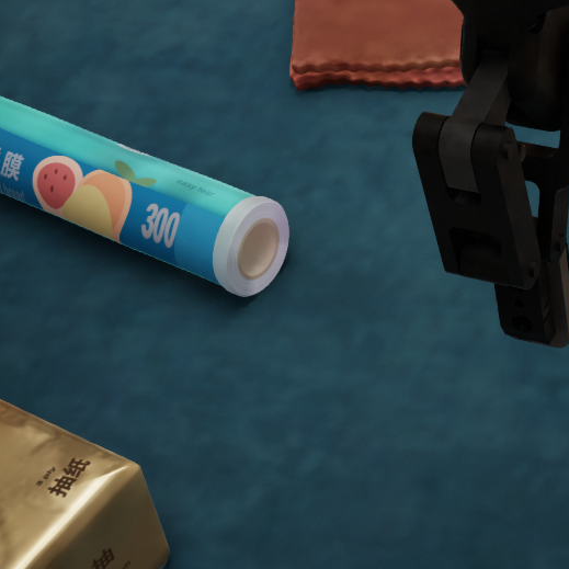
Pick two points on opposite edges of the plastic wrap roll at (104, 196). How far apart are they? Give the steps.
Physical size ≈ 4.6 cm
Endpoints: (91, 231), (124, 145)
Size in the image = √((124 − 91)² + (231 − 145)²) = 92 px
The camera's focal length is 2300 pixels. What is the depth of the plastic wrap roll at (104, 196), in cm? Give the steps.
Depth = focal length × physical size ÷ size in the image = 2300 × 4.6 ÷ 92 = 115.0 cm
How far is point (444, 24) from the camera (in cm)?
126.8
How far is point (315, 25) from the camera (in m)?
1.283
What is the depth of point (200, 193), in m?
1.136
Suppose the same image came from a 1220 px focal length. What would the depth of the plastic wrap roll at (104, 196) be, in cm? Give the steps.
Depth = focal length × physical size ÷ size in the image = 1220 × 4.6 ÷ 92 = 61.0 cm
